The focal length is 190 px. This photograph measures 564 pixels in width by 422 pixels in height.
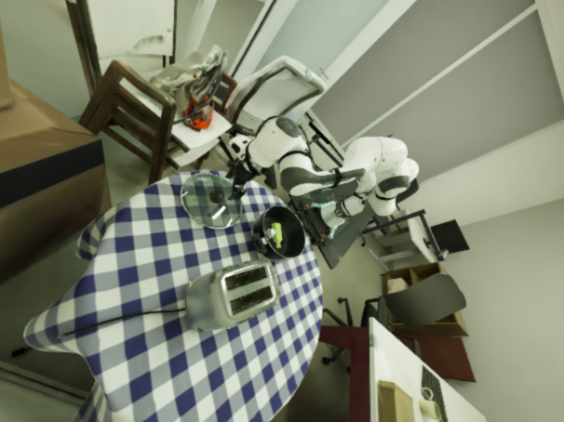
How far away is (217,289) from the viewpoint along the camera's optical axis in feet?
1.514

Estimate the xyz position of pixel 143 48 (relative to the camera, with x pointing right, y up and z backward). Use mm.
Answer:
(-688, 812, -980)

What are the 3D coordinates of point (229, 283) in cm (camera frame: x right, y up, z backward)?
(-16.7, -23.6, -61.3)

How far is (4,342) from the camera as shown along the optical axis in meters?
0.758

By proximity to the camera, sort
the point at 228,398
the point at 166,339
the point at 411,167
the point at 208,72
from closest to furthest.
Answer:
the point at 166,339
the point at 228,398
the point at 411,167
the point at 208,72

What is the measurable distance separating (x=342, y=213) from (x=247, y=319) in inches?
31.78

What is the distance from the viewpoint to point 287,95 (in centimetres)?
122.9

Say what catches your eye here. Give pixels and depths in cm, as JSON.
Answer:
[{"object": "wooden chair", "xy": [132, 112], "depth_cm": 84.9}, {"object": "desk chair", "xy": [444, 293], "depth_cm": 158.4}, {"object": "white rectangular panel", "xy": [152, 15], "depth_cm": 92.1}, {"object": "silver toaster", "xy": [224, 288], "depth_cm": 47.0}, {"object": "glass pot lid", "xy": [198, 191], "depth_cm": 71.6}, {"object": "black pot", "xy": [289, 246], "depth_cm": 92.8}]

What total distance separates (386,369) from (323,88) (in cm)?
169.8

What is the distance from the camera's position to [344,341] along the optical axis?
120.5 cm

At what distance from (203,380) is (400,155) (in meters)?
0.866

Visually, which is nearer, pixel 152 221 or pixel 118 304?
pixel 118 304

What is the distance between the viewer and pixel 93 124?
38.49 inches

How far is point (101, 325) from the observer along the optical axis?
44.1 centimetres

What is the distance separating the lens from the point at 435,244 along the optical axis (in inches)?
45.00

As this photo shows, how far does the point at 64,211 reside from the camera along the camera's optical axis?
0.750 metres

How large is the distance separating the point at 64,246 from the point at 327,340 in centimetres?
162.0
